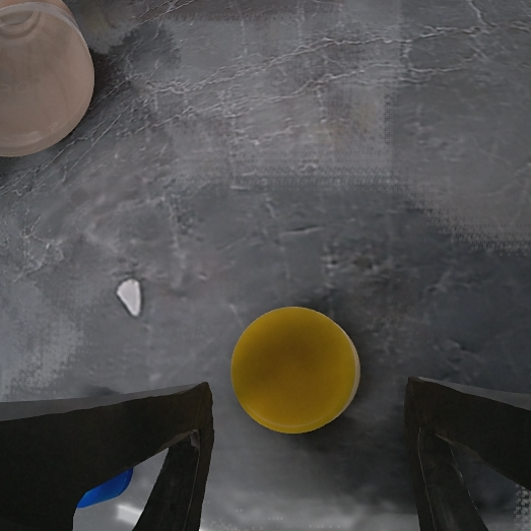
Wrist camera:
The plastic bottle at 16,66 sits 0.102 m from the camera.
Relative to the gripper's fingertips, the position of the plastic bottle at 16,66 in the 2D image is higher.
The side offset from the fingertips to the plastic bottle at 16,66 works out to 0.100 m left.
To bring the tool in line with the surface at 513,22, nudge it right.
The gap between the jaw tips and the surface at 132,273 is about 0.072 m.
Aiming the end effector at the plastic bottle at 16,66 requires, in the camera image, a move up.
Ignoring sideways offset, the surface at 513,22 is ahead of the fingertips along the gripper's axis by 0.052 m.
